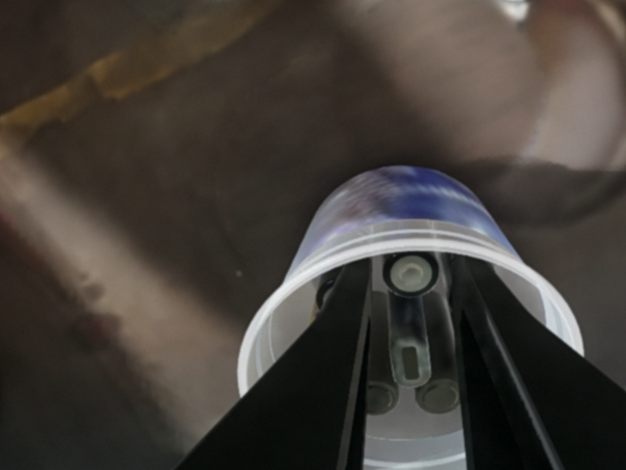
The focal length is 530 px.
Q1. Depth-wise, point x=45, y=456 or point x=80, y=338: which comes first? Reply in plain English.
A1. Point x=80, y=338 is closer to the camera.

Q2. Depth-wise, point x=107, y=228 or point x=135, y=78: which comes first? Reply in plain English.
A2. Point x=135, y=78 is closer to the camera.

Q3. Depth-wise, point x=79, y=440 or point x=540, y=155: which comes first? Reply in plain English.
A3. Point x=540, y=155 is closer to the camera.

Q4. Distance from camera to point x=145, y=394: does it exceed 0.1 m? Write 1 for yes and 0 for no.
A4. 1

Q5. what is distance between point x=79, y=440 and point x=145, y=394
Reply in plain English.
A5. Approximately 0.067 m.

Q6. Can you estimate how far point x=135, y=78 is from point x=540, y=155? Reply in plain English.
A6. They're about 0.138 m apart.

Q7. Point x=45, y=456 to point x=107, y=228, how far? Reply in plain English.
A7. 0.171 m or so.

